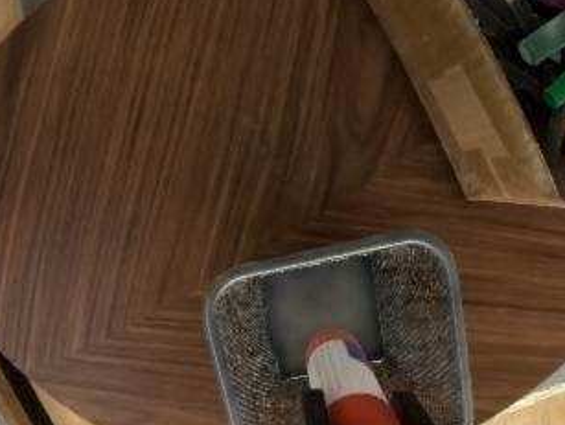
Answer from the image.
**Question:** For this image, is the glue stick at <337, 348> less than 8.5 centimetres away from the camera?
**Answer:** no

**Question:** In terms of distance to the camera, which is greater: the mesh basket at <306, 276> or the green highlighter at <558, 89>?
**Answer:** the mesh basket

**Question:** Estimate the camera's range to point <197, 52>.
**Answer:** about 29.3 centimetres

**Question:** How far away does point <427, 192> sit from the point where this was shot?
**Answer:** about 29.6 centimetres

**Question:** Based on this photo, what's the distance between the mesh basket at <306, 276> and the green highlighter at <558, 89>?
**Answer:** about 17.4 centimetres

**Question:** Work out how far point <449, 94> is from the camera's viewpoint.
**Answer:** about 24.4 centimetres

